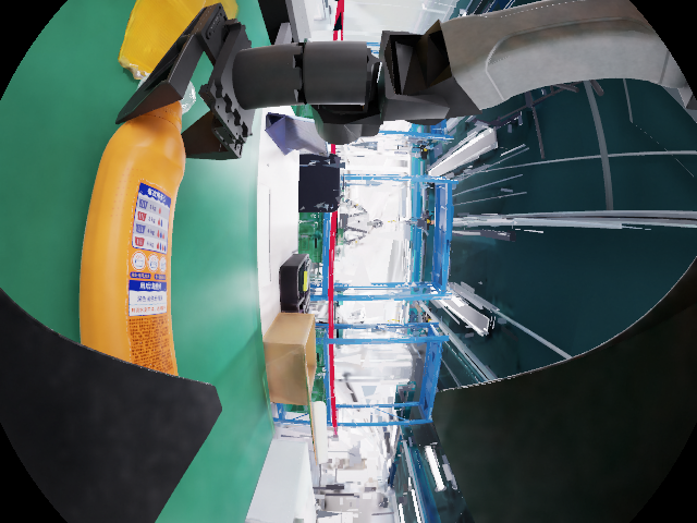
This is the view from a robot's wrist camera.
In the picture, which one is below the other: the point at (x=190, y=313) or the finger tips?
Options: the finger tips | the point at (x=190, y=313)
the finger tips
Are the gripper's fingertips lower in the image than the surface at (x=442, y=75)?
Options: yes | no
yes
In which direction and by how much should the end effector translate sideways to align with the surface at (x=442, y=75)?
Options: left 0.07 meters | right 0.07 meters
right 0.07 meters
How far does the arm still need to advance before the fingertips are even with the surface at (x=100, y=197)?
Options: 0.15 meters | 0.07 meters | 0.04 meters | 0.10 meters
0.07 meters
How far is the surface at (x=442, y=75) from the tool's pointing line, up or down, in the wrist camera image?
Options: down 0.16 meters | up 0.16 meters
up 0.16 meters
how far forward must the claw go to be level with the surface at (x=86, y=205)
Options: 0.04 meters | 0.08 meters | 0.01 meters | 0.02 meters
0.08 meters
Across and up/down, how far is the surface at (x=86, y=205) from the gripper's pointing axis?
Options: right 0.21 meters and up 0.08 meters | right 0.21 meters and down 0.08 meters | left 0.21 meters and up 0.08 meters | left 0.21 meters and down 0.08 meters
left 0.21 meters and up 0.08 meters
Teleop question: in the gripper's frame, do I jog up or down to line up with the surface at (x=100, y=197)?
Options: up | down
up
